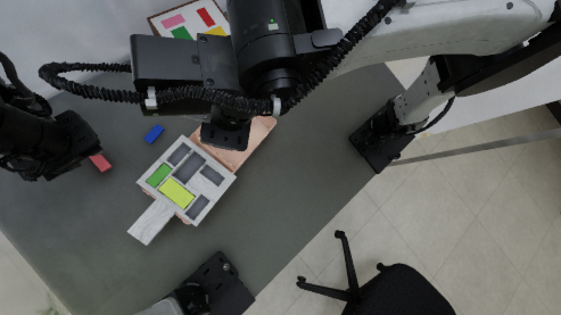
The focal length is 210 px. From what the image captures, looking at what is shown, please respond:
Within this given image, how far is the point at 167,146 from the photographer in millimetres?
477

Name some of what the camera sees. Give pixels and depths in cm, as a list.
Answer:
- small blue block (148, 138): 46.3 cm
- small green block (158, 179): 38.6 cm
- slotted board (201, 172): 41.3 cm
- light green block (178, 192): 38.9 cm
- small pink block (101, 165): 43.2 cm

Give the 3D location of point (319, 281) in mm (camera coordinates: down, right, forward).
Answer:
(726, 225, 1245)

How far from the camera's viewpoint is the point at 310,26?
0.167 m

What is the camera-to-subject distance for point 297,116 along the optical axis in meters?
0.570

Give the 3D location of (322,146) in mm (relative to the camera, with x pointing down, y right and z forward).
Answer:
(-31, 112, 574)

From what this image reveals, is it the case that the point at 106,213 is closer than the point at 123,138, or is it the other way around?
the point at 106,213

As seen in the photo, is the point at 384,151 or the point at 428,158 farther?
the point at 428,158

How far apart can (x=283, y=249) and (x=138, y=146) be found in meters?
0.402

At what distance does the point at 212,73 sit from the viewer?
0.176m

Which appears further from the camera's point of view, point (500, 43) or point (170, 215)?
point (170, 215)

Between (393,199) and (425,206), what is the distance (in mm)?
268

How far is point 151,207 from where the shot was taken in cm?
37.4

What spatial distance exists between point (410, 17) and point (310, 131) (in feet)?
1.394

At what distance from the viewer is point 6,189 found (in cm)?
39.4

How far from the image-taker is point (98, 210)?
424 mm

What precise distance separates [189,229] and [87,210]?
0.197m

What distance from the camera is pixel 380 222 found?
1.412 m
